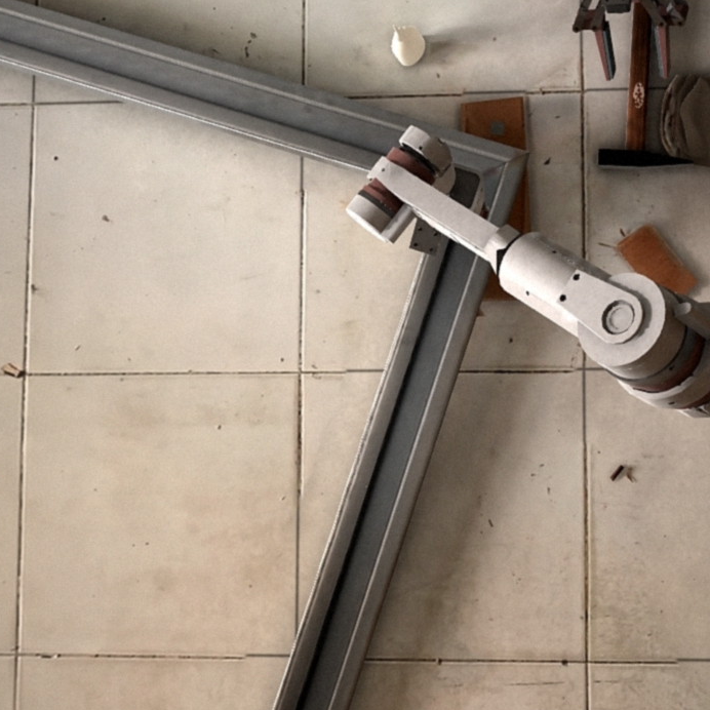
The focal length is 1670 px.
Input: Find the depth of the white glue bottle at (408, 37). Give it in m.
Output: 1.8
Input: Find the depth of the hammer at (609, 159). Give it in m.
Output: 1.8
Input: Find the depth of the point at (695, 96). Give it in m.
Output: 1.8
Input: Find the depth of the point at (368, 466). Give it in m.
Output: 1.7
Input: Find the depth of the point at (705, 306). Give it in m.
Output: 1.1
